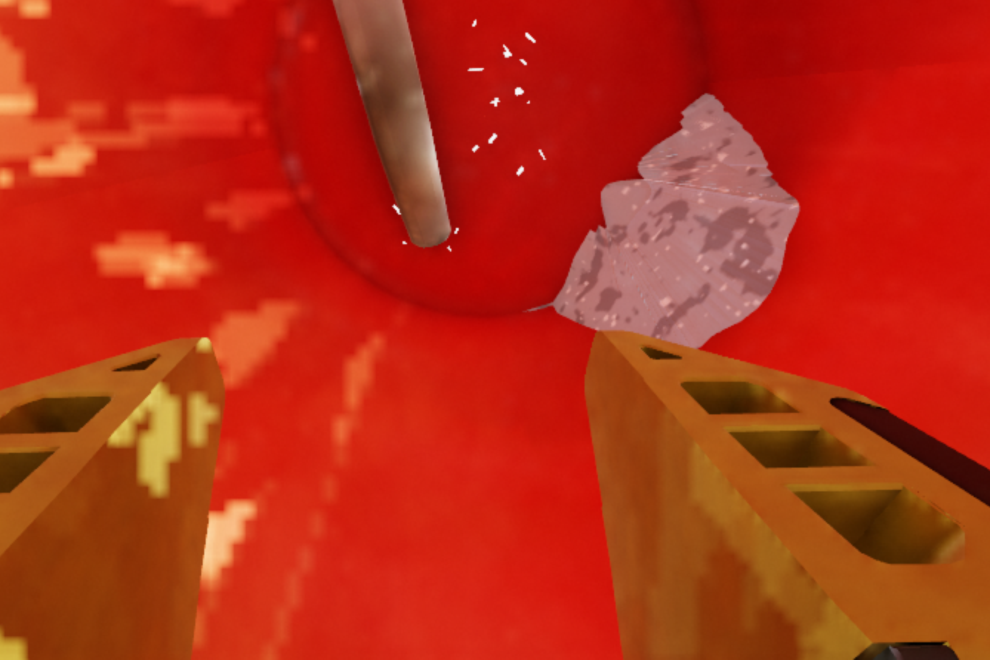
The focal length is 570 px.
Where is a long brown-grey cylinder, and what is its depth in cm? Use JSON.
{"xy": [404, 104], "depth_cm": 25.6}
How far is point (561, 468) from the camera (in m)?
0.215
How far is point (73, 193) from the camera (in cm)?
17.0
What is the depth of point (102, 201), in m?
0.180
